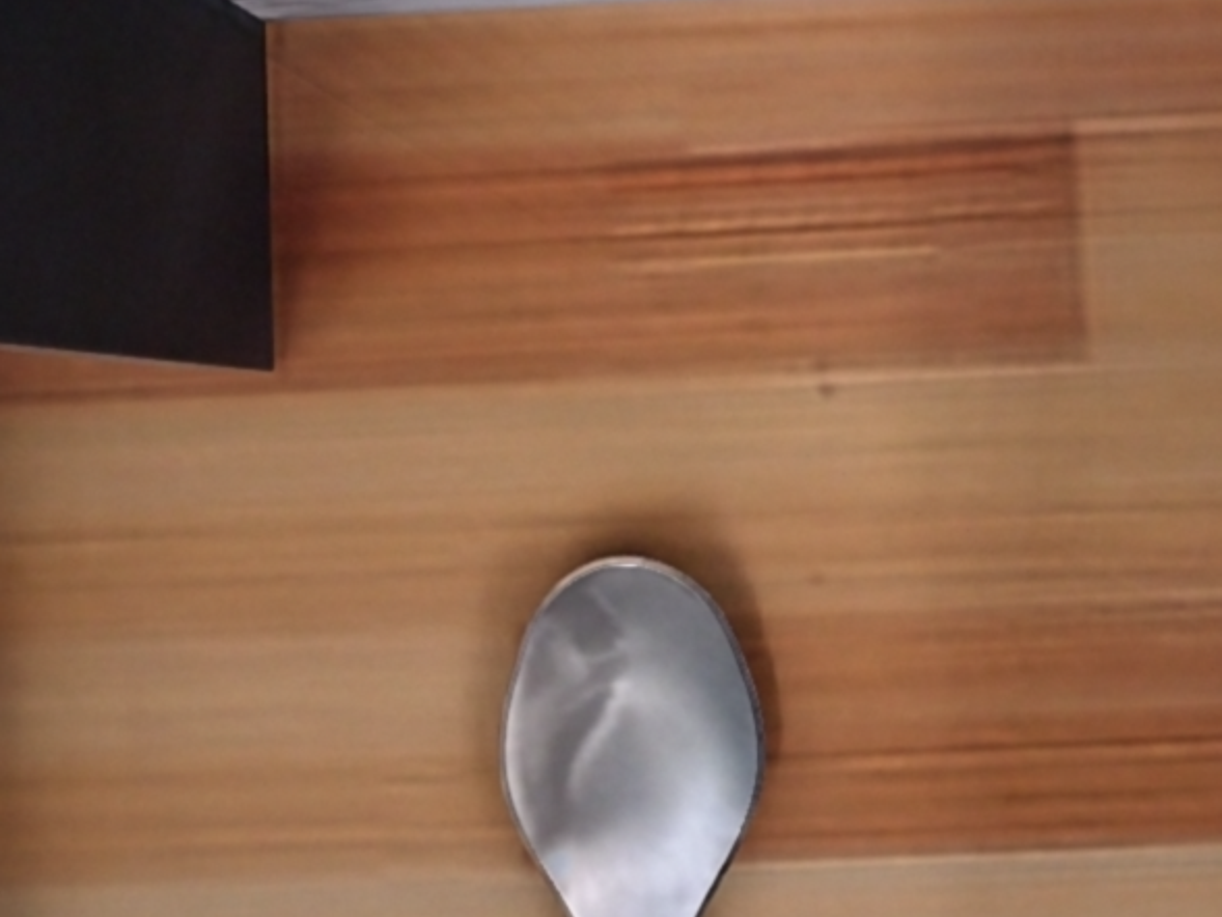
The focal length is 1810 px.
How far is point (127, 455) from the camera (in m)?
0.233
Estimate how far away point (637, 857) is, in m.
0.224
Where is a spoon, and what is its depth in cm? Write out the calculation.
Pixel: (685, 762)
Endpoints: (497, 756), (765, 756)
Apparent span = 765 - 497 = 268 px
Actual span ≈ 3.3 cm
Depth = focal length × actual span / apparent span = 1810 × 3.3 / 268 = 22.3 cm
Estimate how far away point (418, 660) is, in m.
0.230
